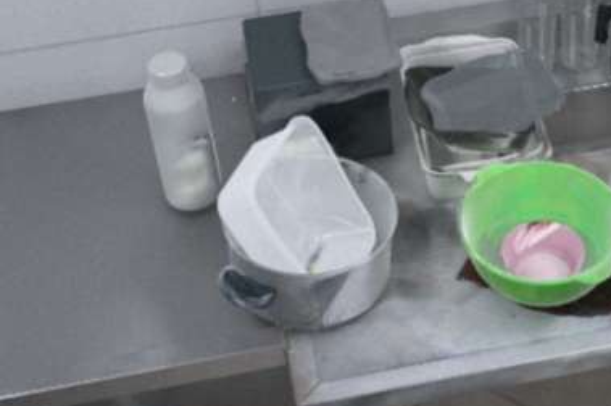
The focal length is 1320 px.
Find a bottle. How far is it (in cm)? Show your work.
Position in the image: (197, 166)
Edge pixels: (151, 137), (210, 124)
Size in pixels = sqrt((210 - 151)^2 + (137 - 124)^2) = 60 px
True size: about 9.3 cm
Depth = focal length * true size / size in pixels = 1320 * 9.3 / 60 = 204.6 cm
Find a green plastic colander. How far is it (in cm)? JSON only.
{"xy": [537, 200], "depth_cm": 205.2}
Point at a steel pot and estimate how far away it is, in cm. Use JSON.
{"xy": [305, 302], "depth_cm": 189.6}
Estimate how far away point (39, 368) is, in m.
1.905
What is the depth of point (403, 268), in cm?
204.1
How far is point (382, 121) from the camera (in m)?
2.194
